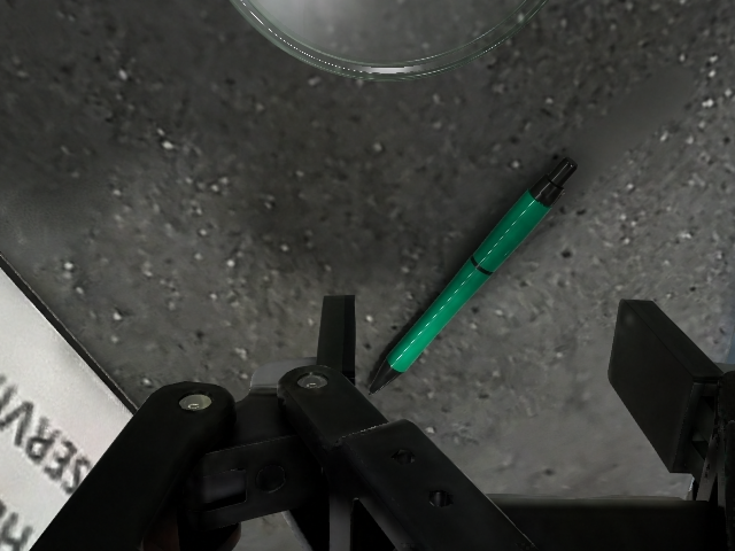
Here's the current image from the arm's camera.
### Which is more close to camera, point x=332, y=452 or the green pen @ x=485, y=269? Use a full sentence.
Of point x=332, y=452 and the green pen @ x=485, y=269, nearest the camera position is point x=332, y=452.

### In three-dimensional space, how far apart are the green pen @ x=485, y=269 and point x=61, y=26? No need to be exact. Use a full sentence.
A straight line from the green pen @ x=485, y=269 to point x=61, y=26 would be 17 cm long.

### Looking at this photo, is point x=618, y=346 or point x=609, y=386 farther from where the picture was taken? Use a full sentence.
Out of point x=618, y=346 and point x=609, y=386, the one further from the camera is point x=609, y=386.

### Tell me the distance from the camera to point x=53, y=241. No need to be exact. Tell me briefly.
Point x=53, y=241 sits 28 cm from the camera.

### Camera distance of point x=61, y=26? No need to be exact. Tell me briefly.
The depth at point x=61, y=26 is 23 cm.

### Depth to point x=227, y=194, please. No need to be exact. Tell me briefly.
In camera coordinates, point x=227, y=194 has a depth of 27 cm.

